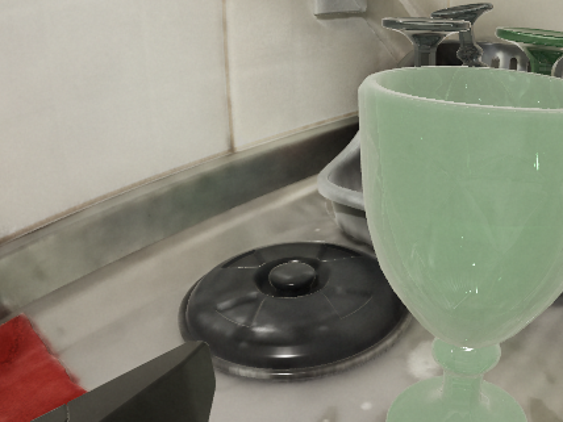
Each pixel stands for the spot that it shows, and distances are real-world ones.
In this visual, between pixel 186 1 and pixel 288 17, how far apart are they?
0.339ft

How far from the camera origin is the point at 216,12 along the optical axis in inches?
15.77

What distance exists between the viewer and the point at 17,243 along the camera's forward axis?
329 millimetres

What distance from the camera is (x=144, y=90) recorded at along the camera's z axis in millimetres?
378

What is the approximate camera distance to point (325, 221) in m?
0.448

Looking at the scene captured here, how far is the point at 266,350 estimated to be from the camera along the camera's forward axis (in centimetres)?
27.5

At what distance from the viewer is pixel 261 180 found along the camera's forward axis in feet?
1.482

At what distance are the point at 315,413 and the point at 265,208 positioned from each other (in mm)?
221

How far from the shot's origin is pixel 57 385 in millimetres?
273

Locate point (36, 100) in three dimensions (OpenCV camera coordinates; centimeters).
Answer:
(-15.6, -7.2, 32.4)

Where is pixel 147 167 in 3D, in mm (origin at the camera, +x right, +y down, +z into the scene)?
(-98, -33, 396)

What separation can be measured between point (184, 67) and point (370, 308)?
8.83 inches

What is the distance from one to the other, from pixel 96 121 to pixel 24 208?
74 millimetres

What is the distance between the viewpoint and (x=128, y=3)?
350 mm

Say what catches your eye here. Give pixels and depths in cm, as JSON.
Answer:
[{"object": "upturned goblet", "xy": [429, 34], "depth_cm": 36.1}, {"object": "light green goblet", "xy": [522, 213], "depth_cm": 13.7}, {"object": "black round pot lid", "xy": [287, 321], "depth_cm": 28.7}]
